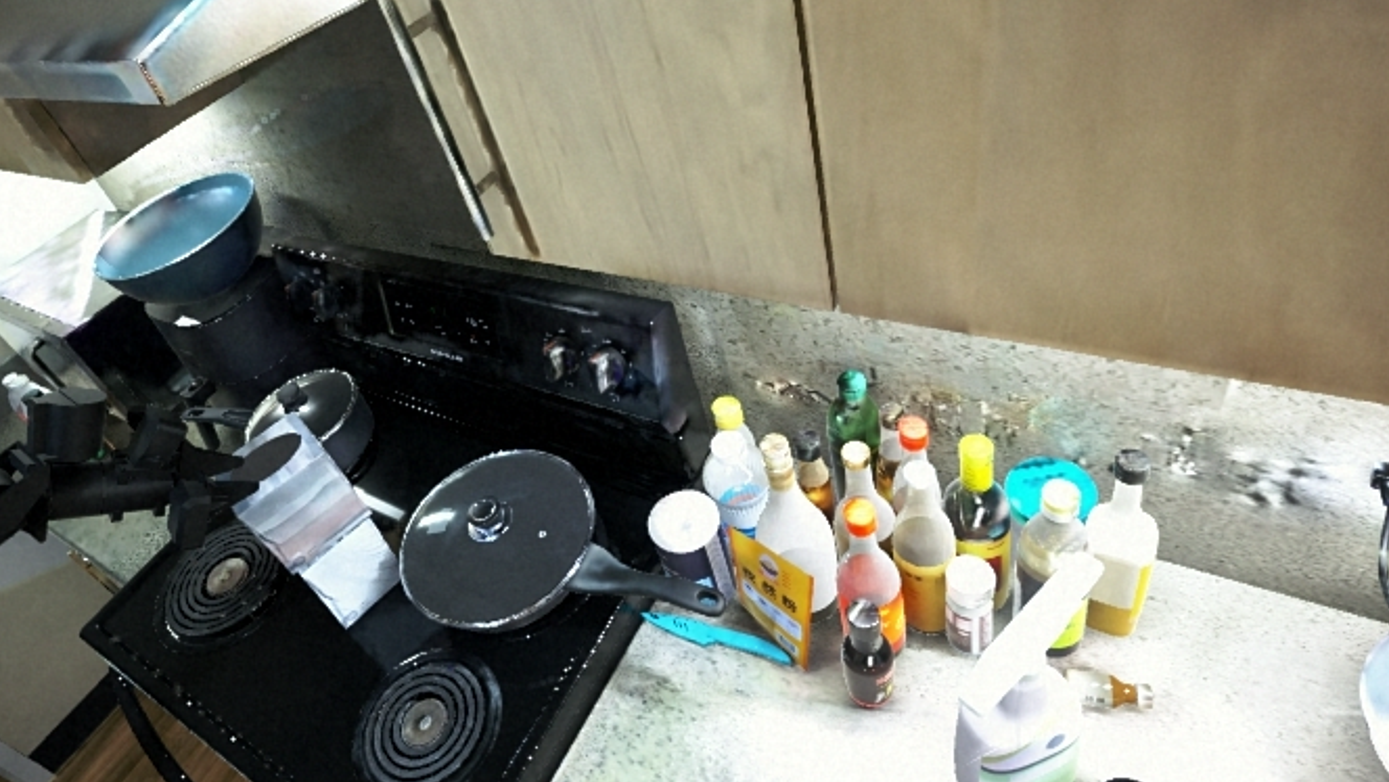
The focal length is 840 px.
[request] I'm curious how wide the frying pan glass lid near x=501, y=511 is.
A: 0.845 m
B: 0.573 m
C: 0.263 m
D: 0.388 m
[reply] C
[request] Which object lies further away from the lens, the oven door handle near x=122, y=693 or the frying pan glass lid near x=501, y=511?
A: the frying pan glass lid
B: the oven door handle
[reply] B
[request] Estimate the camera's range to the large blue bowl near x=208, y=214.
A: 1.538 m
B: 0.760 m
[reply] A
